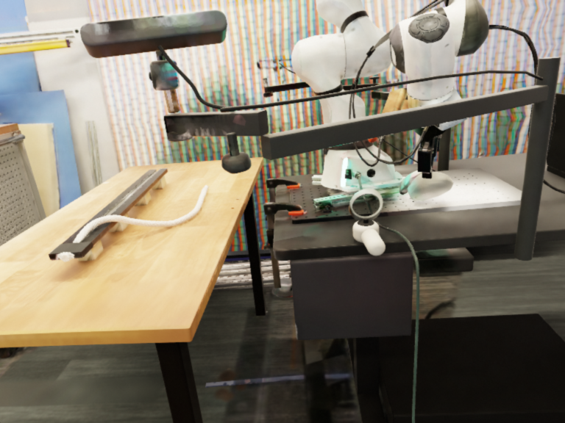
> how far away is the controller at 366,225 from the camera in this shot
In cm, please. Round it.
88 cm
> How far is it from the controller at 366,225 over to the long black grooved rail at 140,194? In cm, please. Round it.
67 cm
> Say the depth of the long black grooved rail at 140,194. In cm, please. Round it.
118 cm
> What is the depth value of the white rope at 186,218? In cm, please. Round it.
110 cm
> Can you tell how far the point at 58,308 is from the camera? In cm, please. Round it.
73 cm
